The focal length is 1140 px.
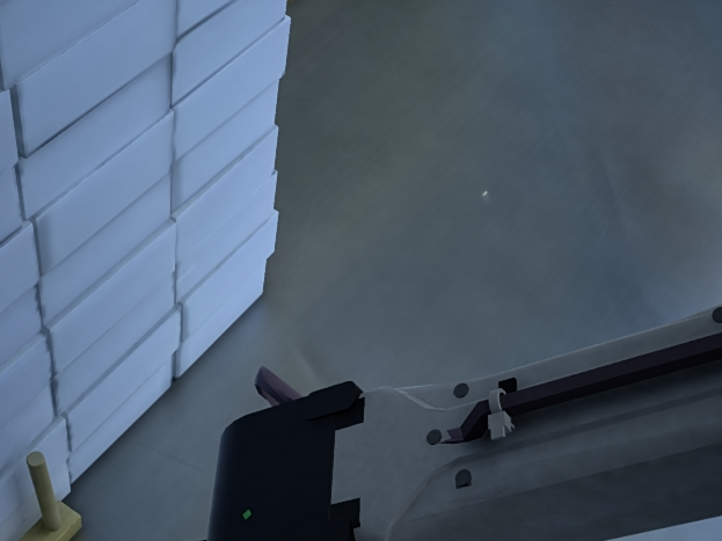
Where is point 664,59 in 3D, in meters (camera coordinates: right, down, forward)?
(0.281, -0.195, 1.048)

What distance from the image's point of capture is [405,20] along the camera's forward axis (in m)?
1.030

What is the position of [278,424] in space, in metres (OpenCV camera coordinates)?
(-0.029, 0.054, 0.399)

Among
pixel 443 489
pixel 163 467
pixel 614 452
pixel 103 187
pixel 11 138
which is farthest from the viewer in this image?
pixel 163 467

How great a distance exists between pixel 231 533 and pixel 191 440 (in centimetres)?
35.3

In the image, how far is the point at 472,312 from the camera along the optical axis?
82.6cm

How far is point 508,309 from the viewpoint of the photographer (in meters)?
0.832

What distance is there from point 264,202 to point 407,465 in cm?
38.7

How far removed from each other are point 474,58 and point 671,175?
20.2 centimetres

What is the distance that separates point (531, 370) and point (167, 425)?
0.419 m

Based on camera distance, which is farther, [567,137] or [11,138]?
[567,137]

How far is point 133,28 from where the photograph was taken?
49.0 centimetres

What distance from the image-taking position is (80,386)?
25.00 inches

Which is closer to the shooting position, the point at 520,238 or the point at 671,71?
the point at 520,238

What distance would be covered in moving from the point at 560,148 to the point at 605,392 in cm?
63.6

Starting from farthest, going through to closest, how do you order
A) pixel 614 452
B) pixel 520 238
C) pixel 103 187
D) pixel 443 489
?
pixel 520 238
pixel 103 187
pixel 443 489
pixel 614 452

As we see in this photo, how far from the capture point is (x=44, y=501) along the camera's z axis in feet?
2.061

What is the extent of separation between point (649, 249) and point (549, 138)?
13.4cm

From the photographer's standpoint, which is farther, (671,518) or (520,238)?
(520,238)

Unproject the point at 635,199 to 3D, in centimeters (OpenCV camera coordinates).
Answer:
(22.4, -5.8, 92.4)

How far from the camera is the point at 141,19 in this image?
491mm

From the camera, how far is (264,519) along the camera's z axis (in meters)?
0.377

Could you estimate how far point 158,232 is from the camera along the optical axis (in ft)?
2.027
